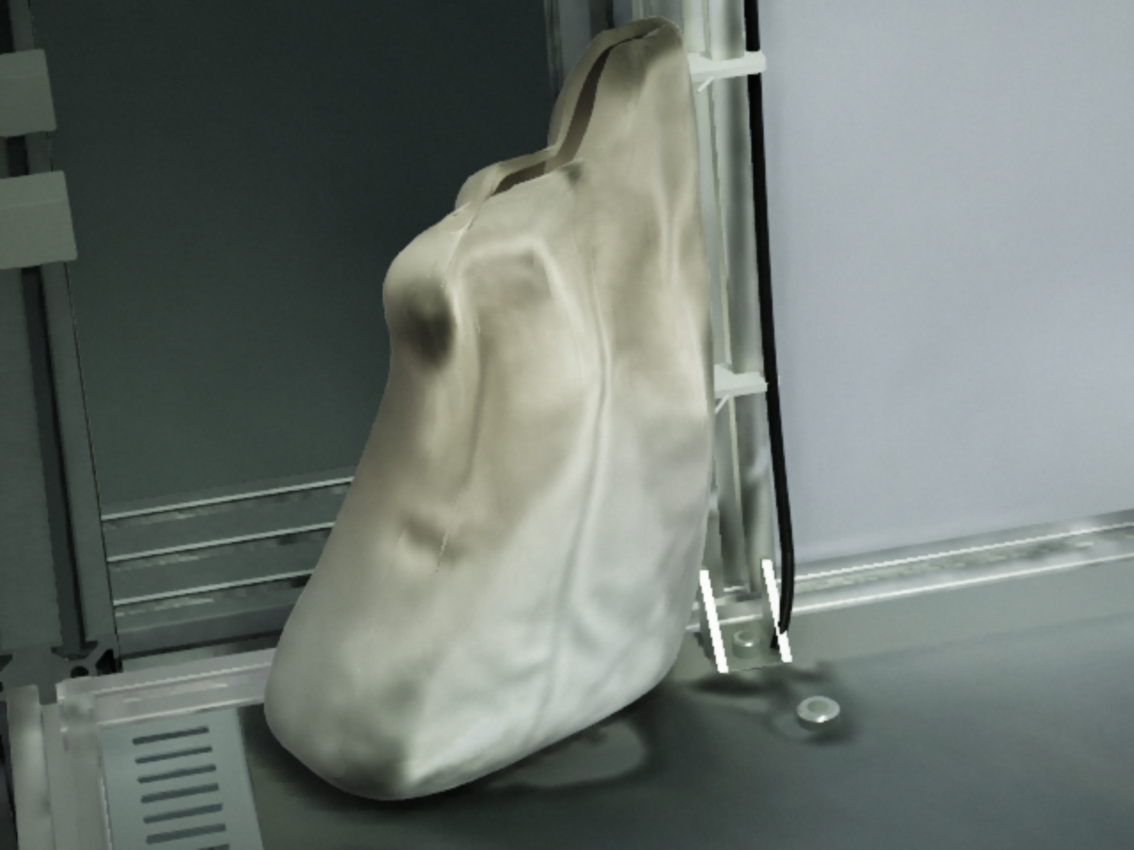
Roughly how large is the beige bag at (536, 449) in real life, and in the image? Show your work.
Real size: about 25.3 cm
Edge pixels: (435, 793), (664, 17)
Size in pixels = sqrt((664 - 435)^2 + (793 - 17)^2) = 809 px
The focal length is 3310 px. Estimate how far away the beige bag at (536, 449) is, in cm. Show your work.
Distance from the camera = focal length * real size / size in pixels = 3310 * 25.3 / 809 = 103.5 cm
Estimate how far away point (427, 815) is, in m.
1.048
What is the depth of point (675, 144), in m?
1.019
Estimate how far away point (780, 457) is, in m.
1.105
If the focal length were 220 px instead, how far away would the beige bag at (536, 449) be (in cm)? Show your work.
Distance from the camera = focal length * real size / size in pixels = 220 * 25.3 / 809 = 6.9 cm
